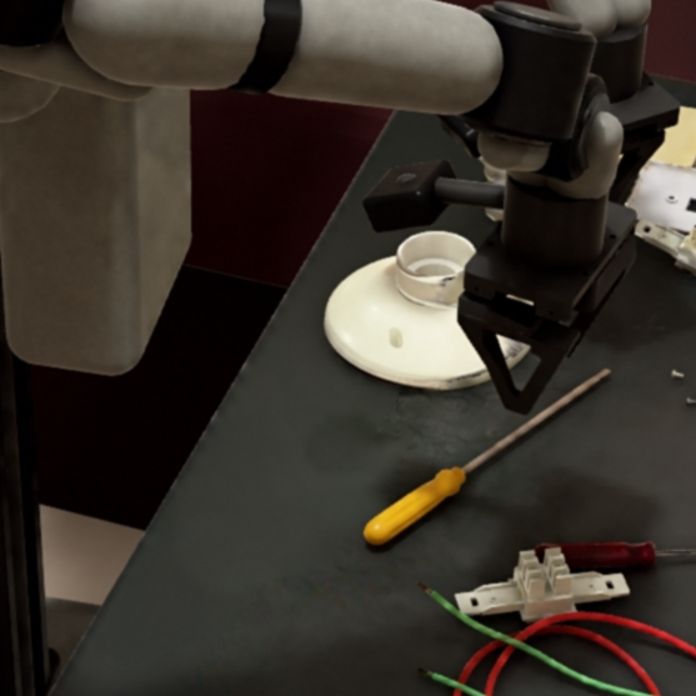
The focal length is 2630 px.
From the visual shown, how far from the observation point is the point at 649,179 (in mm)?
1919

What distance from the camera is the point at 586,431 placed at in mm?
1697

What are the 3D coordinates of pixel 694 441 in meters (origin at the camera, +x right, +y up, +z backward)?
(0.223, -0.060, -1.693)

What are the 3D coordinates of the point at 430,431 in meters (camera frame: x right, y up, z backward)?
(0.053, -0.054, -1.693)

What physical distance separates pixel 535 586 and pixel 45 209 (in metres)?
0.40

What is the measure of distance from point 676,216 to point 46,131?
19.51 inches

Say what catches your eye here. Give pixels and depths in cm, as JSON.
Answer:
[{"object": "white switch module", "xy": [527, 600], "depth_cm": 154.5}, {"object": "red handled screwdriver", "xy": [581, 559], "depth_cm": 158.6}, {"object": "red wire", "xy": [684, 645], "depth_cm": 153.4}, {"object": "yellow handled screwdriver", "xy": [440, 486], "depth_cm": 162.8}]

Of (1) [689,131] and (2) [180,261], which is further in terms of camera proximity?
(1) [689,131]

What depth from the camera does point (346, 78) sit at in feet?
4.10

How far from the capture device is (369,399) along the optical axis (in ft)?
5.63

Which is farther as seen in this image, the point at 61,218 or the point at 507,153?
the point at 61,218

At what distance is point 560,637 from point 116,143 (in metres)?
0.41

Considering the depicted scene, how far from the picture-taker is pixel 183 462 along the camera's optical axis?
259.3 centimetres

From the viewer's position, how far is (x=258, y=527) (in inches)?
63.63

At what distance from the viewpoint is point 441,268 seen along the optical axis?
1768 mm

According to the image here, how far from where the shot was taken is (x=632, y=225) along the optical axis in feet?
4.88

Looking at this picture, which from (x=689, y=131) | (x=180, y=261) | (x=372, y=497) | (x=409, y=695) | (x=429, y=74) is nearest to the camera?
(x=429, y=74)

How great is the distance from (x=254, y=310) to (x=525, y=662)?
960 mm
